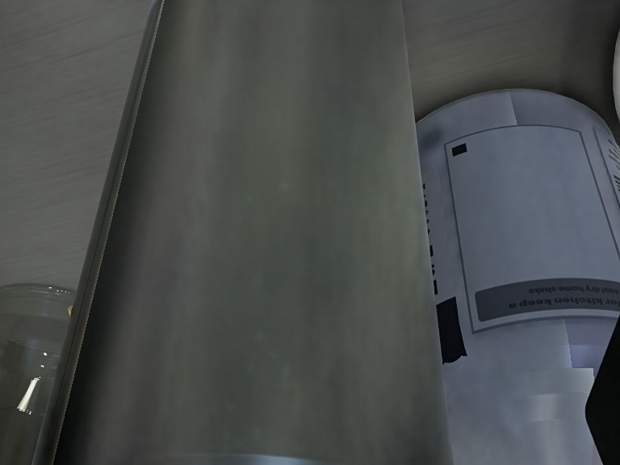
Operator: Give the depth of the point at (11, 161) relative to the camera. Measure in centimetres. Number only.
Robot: 31.4
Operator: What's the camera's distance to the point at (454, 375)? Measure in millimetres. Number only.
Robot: 216
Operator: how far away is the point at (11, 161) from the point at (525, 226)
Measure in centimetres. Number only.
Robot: 22.7
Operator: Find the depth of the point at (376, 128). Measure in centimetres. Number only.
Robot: 10.2
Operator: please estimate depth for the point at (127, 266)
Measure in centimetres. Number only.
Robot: 8.4
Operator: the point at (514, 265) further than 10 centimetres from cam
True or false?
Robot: true
